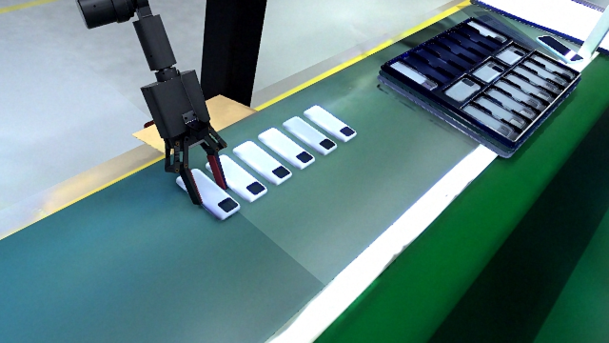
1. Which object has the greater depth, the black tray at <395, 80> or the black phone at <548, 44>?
The black phone
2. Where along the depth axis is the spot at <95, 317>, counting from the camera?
Approximately 758 millimeters
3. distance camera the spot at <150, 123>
Approximately 2167 millimeters
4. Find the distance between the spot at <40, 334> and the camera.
Approximately 724 millimeters
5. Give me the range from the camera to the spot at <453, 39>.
Approximately 1577 millimeters
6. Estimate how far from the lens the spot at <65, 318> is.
Approximately 748 millimeters
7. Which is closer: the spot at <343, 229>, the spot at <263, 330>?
The spot at <263, 330>
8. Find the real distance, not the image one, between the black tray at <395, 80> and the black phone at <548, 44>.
Approximately 749 millimeters
